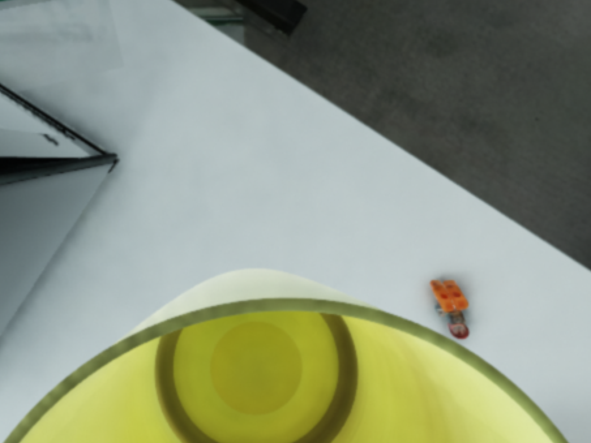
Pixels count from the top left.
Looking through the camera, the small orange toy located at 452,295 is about 36.1 centimetres away.
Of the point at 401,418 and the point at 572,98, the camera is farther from the point at 572,98.
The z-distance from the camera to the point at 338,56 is 109.6 centimetres.
